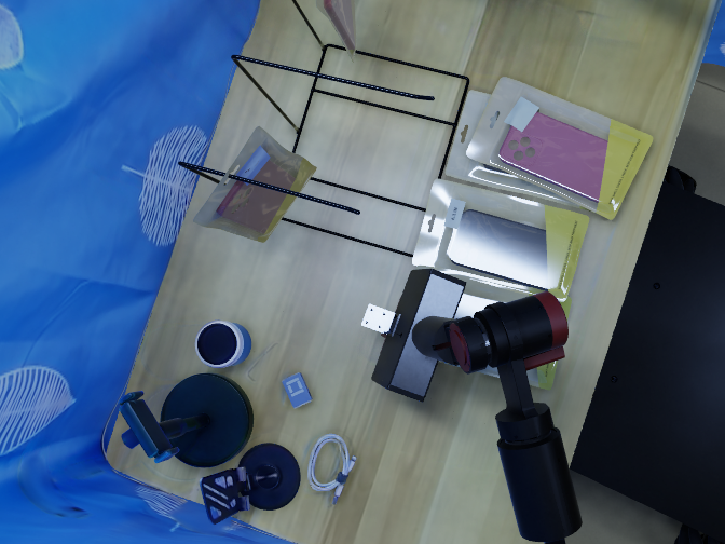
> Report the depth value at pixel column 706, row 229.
139.0 centimetres
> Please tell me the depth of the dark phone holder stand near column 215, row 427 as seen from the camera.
104.2 centimetres
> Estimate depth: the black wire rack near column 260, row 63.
79.9 centimetres
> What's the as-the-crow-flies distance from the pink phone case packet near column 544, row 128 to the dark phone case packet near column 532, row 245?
15.3 centimetres
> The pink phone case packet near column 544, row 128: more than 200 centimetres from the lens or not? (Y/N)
N
